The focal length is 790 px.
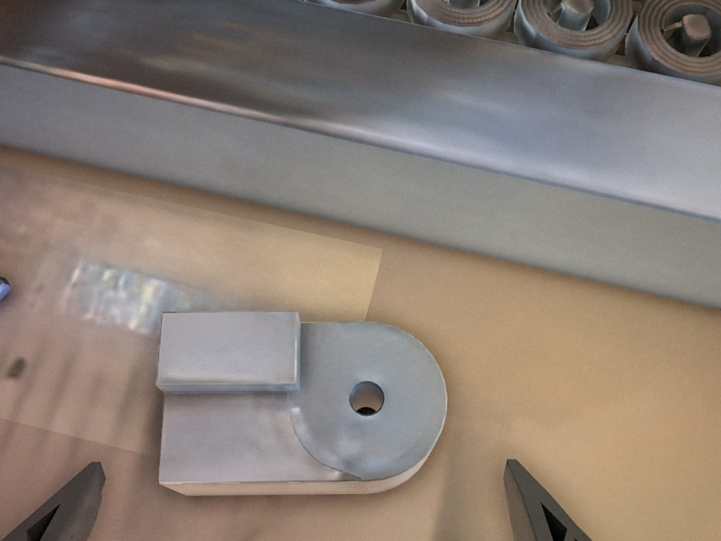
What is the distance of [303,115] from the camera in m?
0.130

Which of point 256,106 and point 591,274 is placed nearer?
point 256,106

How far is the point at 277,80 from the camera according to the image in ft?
0.435

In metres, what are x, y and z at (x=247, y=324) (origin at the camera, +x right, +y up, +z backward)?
(-0.018, -0.009, -0.126)

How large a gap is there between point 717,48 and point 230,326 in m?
0.107

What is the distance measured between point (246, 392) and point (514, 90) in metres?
0.066

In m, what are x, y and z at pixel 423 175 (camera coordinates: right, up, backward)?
(0.011, 0.016, -0.134)

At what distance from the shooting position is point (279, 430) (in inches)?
4.95

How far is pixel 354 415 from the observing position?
0.417 feet

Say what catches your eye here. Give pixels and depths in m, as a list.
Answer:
- grey metal block (268, 425): 0.126 m

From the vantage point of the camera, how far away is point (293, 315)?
0.415 feet

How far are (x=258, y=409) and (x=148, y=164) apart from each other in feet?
0.197

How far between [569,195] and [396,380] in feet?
0.135

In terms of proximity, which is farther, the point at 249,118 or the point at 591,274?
the point at 591,274

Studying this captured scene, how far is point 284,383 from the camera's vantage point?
0.123 metres

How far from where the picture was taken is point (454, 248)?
160 mm

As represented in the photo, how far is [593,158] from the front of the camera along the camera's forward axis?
12.7 cm
